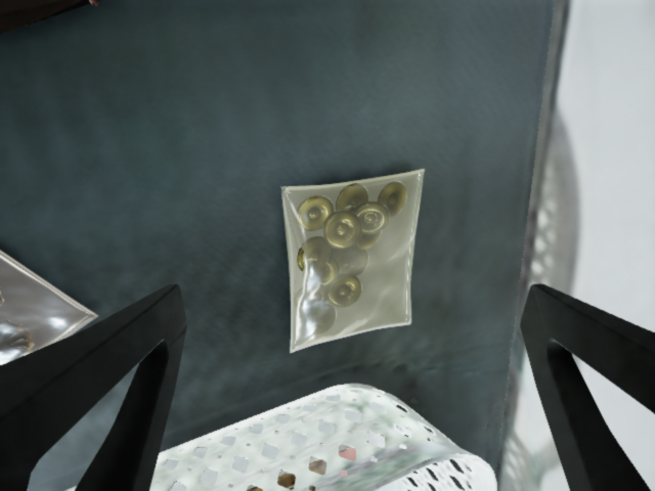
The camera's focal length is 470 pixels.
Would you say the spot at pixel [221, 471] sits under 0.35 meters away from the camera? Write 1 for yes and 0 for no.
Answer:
1
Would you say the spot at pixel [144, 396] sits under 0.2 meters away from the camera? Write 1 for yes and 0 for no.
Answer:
1
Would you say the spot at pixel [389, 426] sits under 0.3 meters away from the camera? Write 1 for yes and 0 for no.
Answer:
1
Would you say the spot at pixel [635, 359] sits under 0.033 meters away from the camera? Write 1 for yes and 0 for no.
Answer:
0
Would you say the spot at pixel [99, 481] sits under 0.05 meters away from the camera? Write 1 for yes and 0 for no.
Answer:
0
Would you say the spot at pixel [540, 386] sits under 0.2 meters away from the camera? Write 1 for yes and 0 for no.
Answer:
1
